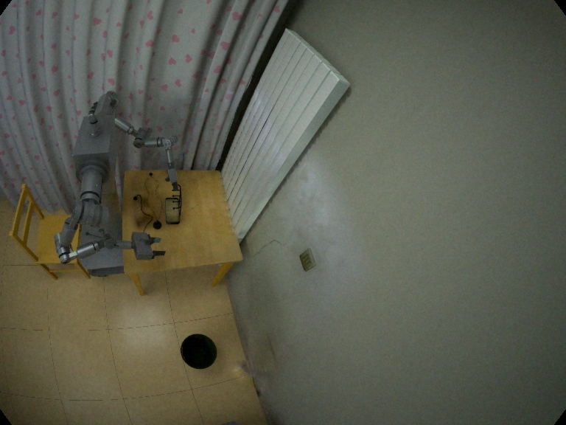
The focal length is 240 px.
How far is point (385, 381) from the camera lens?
0.670m

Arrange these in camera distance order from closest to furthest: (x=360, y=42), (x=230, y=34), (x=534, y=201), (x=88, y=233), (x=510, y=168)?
(x=534, y=201) < (x=510, y=168) < (x=360, y=42) < (x=230, y=34) < (x=88, y=233)

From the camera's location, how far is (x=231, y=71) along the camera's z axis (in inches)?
49.96

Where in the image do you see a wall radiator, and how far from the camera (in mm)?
[281, 102], 1078 mm

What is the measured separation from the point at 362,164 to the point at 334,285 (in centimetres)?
49.7

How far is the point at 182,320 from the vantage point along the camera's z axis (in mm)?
1786

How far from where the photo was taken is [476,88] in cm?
42.4

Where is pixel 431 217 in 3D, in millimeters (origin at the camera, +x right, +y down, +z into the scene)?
(424, 14, 586)

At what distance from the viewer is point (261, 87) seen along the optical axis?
4.177 ft

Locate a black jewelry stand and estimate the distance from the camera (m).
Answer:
[174, 214], 1.493 m

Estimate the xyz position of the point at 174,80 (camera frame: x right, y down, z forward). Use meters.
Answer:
(-0.677, -0.820, 1.215)

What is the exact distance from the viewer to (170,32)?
3.134 ft

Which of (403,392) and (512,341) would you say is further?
(403,392)

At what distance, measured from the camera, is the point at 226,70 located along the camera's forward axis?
1252 millimetres

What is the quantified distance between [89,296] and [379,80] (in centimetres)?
245.7

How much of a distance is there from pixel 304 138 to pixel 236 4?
0.811 m

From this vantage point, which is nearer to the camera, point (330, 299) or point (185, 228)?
point (330, 299)

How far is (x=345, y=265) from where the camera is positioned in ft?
2.906

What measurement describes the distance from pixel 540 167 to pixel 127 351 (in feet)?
8.160
